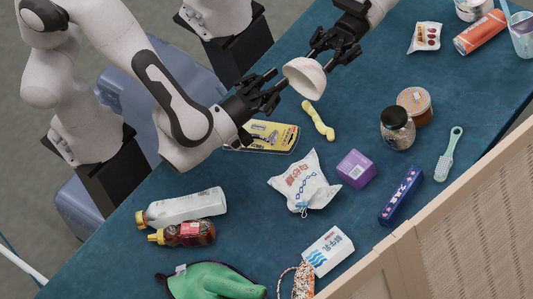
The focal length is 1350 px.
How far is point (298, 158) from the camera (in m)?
3.385
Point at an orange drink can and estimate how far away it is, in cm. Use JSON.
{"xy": [484, 27], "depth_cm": 348.2}
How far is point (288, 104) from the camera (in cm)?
351.2
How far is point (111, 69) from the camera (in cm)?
369.0
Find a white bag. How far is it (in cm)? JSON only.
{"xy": [314, 183], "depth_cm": 324.6}
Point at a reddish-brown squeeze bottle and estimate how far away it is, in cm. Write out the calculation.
Location: (172, 236)
Edges: (162, 235), (215, 231)
Apparent size = sqrt((215 - 162)^2 + (235 - 231)^2) = 53 px
Actual size ≈ 12.6 cm
Depth = focal length * actual size / apparent size = 1350 * 12.6 / 53 = 320.9 cm
